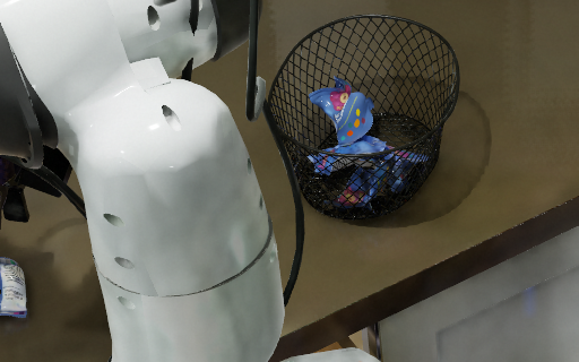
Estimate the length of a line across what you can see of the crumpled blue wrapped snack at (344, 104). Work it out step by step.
Actual size ~ 5.5 cm
Endpoints: (333, 87), (363, 135)
Size in the image = sqrt((363 - 333)**2 + (135 - 87)**2) = 57 px
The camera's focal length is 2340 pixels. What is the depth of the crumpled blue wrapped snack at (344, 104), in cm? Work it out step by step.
Depth = focal length * actual size / size in the image = 2340 * 5.5 / 57 = 225.8 cm
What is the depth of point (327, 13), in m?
2.408
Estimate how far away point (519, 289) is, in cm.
223.3
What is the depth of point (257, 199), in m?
1.417
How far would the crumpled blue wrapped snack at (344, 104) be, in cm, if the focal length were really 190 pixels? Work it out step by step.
Depth = focal length * actual size / size in the image = 190 * 5.5 / 57 = 18.3 cm
